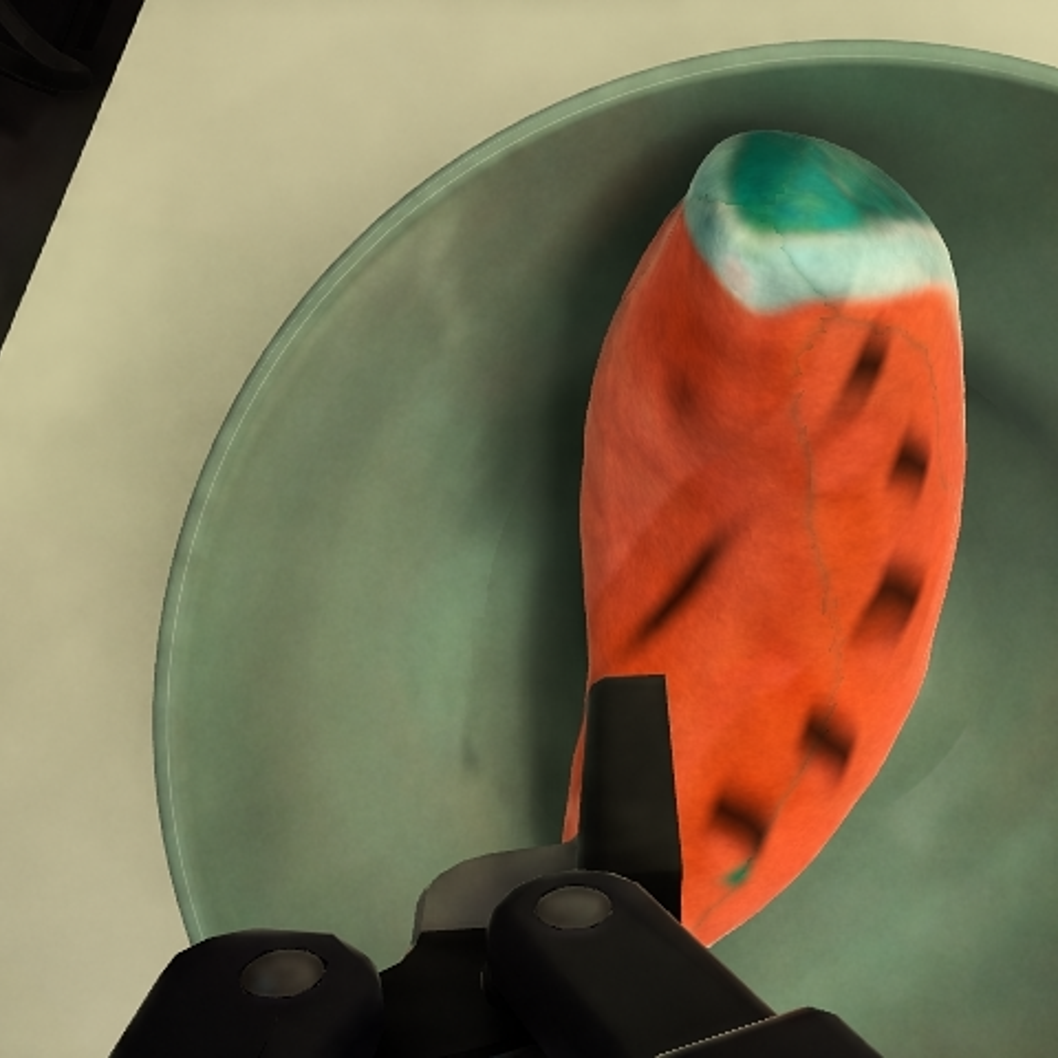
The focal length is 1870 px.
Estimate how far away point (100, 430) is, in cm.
30.7
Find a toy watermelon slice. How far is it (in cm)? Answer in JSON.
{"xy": [792, 265], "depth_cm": 20.3}
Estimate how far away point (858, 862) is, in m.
0.308
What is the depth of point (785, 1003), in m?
0.292
